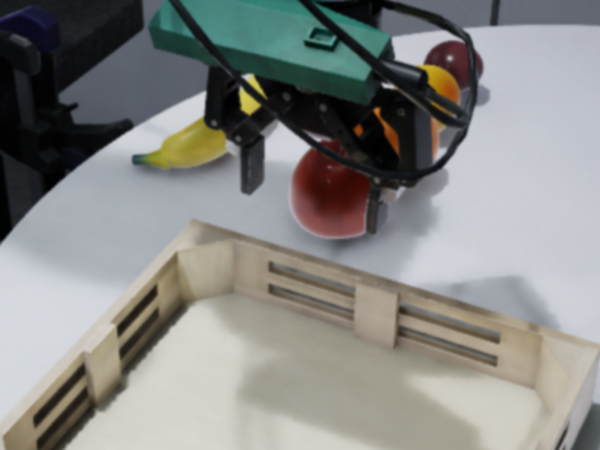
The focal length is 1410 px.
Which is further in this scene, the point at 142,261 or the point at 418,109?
the point at 142,261

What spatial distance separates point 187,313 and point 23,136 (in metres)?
0.337

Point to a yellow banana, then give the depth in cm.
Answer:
(207, 141), 113.2 cm

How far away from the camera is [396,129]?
84.7cm

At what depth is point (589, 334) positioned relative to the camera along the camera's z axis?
0.984 m

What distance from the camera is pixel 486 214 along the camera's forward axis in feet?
3.609

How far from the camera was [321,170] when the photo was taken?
1039 mm

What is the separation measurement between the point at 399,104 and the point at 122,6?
584mm

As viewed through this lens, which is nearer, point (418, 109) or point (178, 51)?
point (178, 51)

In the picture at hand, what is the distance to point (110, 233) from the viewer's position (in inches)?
42.30

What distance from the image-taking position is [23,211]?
2.376m

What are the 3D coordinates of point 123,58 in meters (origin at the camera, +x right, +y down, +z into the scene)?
(-0.296, -0.279, 2.370)

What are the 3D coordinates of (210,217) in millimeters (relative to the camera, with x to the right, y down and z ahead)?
(-70, -6, 1093)

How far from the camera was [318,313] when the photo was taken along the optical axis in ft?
3.220

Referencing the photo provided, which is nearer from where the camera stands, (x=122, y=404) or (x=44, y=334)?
(x=122, y=404)

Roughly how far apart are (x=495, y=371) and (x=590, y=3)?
3.563 feet

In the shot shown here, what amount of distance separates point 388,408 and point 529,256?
208mm

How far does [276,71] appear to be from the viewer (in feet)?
2.490
